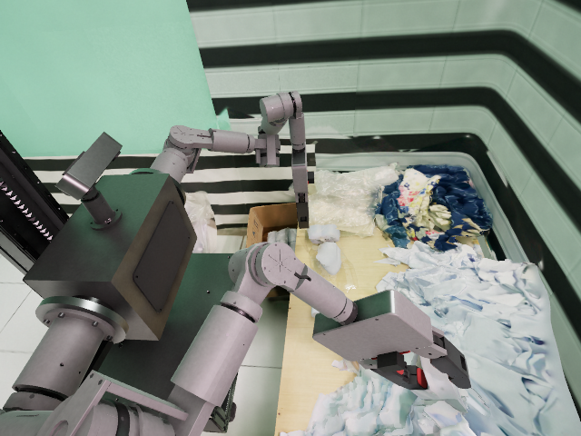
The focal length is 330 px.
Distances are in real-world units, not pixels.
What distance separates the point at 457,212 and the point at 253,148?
30.48 inches

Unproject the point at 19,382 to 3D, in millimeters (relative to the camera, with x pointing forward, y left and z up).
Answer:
(533, 435, -264)

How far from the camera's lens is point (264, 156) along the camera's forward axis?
3.843 ft

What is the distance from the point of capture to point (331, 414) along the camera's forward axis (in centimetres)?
84.0

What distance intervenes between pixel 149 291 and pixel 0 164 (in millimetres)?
405

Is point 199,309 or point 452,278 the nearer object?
point 452,278

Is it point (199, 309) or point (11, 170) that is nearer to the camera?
point (11, 170)

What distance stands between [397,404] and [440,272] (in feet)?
1.333

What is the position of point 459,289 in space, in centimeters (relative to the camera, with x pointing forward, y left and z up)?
(91.0, -46.4, -19.5)

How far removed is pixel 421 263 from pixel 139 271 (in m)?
0.886

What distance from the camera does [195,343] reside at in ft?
1.408

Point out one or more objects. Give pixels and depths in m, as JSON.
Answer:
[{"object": "cream floral garment", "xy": [417, 196], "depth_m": 1.322}, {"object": "blue patterned garment", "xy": [389, 212], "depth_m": 1.306}]

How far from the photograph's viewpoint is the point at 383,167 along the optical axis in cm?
144.9

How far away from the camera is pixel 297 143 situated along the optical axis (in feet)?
3.347

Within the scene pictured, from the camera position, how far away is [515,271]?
3.089ft

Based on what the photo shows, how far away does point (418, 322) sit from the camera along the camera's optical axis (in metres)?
0.519

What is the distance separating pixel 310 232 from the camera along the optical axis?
127.0 cm
